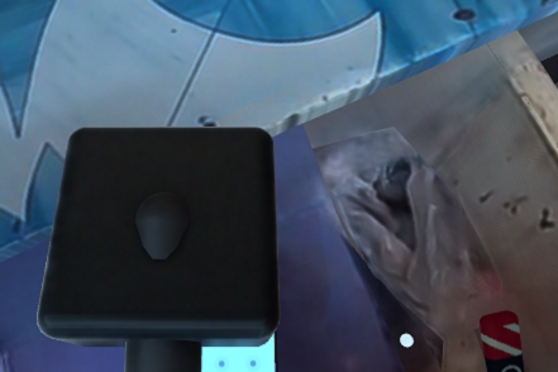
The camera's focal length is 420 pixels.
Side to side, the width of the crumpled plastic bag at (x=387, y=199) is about 6 centimetres.
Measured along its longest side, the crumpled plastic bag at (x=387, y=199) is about 16 centimetres.
